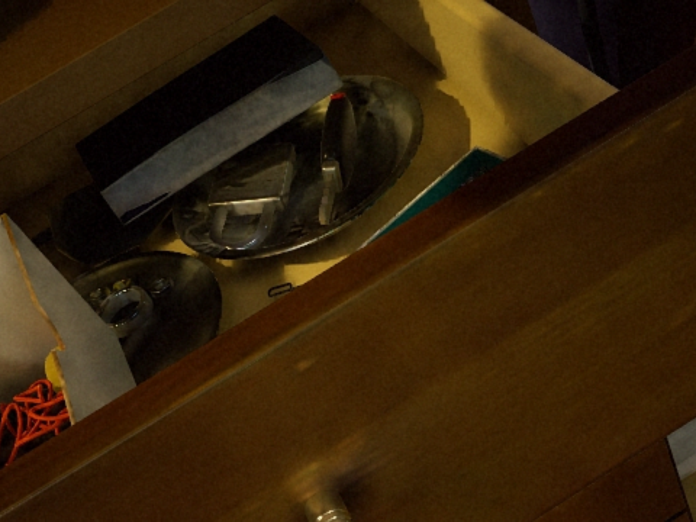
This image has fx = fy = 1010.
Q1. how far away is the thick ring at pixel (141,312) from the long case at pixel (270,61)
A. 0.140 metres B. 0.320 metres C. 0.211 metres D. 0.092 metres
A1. A

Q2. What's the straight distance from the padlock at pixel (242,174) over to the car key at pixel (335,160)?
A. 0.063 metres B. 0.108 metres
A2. A

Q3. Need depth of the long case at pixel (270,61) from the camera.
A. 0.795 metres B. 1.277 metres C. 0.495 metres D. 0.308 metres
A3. C

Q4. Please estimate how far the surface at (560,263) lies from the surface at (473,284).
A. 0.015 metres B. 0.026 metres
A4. B

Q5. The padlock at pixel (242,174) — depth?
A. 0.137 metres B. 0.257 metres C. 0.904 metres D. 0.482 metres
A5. D

